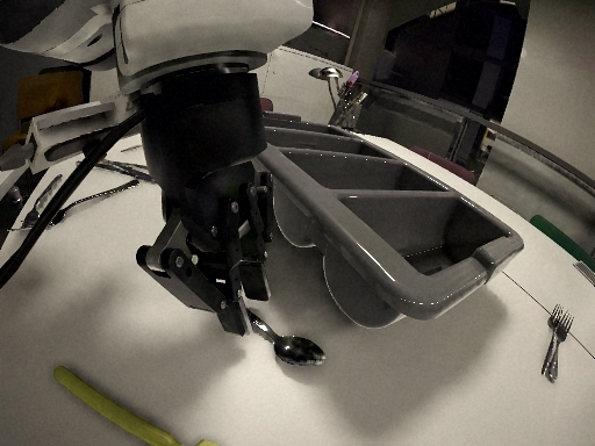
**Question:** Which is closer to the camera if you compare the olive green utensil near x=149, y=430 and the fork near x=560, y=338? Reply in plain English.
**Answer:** That's the olive green utensil.

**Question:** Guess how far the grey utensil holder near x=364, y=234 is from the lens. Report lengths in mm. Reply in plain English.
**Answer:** 188 mm.

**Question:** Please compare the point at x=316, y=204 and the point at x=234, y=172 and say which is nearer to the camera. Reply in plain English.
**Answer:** Should be the point at x=234, y=172.

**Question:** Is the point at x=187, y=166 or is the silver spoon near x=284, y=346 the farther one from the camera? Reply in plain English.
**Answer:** The silver spoon near x=284, y=346, it's more distant.

